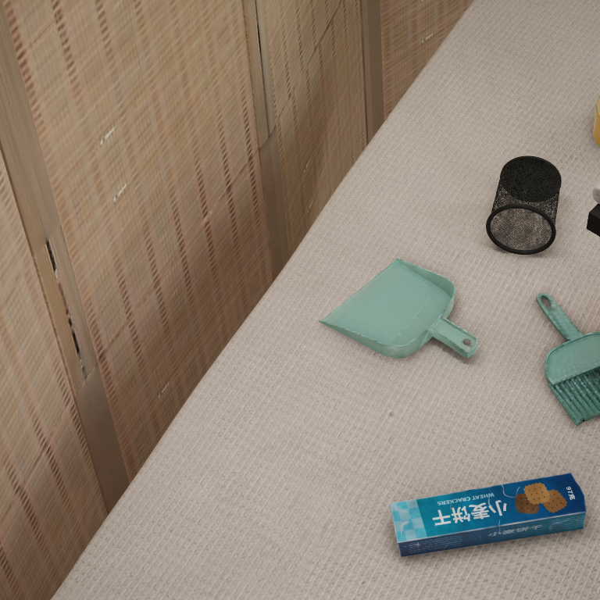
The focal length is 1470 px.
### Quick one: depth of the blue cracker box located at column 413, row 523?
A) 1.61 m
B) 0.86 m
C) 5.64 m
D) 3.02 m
A) 1.61 m

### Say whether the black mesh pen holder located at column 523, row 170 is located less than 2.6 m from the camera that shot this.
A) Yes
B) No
A) Yes

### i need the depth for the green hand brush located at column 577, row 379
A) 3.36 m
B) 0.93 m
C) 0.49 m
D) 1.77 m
D) 1.77 m

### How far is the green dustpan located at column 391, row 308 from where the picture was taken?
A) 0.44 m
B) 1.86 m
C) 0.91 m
B) 1.86 m

